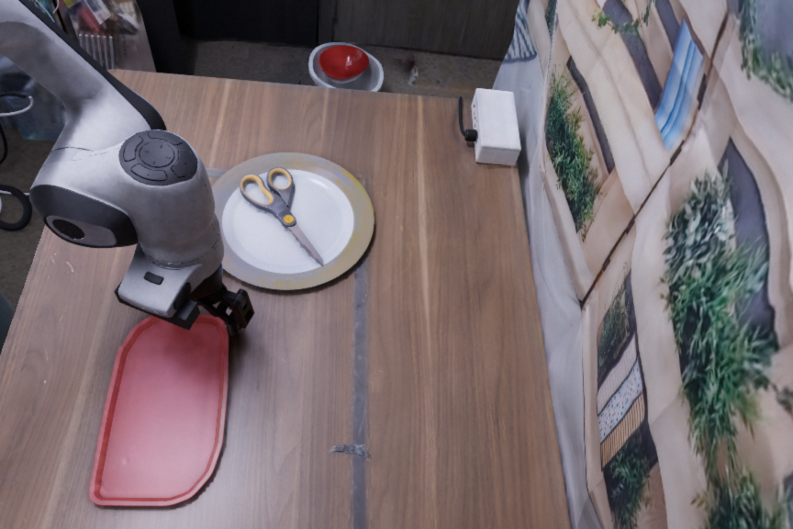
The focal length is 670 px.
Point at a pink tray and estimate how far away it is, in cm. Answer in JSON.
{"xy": [145, 415], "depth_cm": 85.1}
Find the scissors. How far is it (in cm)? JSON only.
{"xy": [281, 214], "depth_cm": 103.0}
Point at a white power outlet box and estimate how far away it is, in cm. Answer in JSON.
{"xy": [503, 143], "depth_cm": 113.3}
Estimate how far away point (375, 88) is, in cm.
220.9
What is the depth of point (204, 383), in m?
0.884
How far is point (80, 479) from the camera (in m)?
0.802
